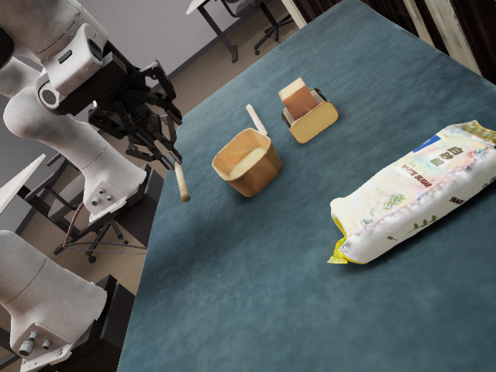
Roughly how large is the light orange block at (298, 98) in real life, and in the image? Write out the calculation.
True size ≈ 5.0 cm
Opposite edges: (286, 106), (309, 91)
Apparent size = sqrt((309 - 286)^2 + (106 - 91)^2) = 27 px
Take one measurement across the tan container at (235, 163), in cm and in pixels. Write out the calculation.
True size ≈ 11.4 cm
Opposite edges: (227, 183), (271, 140)
Apparent size = sqrt((271 - 227)^2 + (183 - 140)^2) = 62 px
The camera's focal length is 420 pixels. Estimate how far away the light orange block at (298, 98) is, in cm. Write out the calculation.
Distance from the camera = focal length * true size / apparent size = 420 * 5.0 / 27 = 77.8 cm
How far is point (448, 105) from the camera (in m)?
0.626
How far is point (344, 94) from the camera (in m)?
0.861
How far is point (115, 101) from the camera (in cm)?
60.8
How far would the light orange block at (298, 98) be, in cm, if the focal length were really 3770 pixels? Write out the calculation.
Distance from the camera = focal length * true size / apparent size = 3770 * 5.0 / 27 = 698.1 cm
